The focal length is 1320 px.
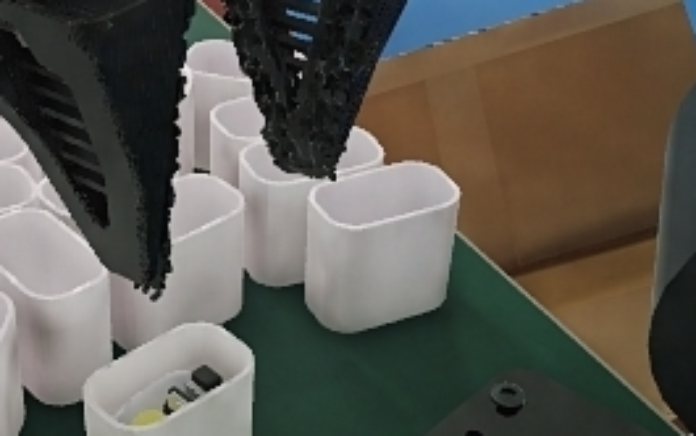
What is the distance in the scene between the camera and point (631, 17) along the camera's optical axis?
112.8 cm

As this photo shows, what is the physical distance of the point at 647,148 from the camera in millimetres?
1148

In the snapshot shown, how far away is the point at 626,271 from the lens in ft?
3.584

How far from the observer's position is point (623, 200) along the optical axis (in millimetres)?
1140

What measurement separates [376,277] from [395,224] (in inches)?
0.78

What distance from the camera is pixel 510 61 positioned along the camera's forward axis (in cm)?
106.0

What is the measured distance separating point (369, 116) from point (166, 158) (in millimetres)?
755

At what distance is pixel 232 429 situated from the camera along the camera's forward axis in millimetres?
357

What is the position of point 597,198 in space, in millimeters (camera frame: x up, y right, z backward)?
(16, 203, -1127)

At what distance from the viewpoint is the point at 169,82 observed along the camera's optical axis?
224 mm

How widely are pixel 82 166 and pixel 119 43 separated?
0.192ft

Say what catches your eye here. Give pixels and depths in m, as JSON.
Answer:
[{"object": "empty white housing", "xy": [392, 261], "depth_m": 0.424}]

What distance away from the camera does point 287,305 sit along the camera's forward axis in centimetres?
44.5

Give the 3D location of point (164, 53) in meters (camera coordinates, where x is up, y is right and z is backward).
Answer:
(0.027, -0.030, -0.218)

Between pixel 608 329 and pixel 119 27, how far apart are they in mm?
856
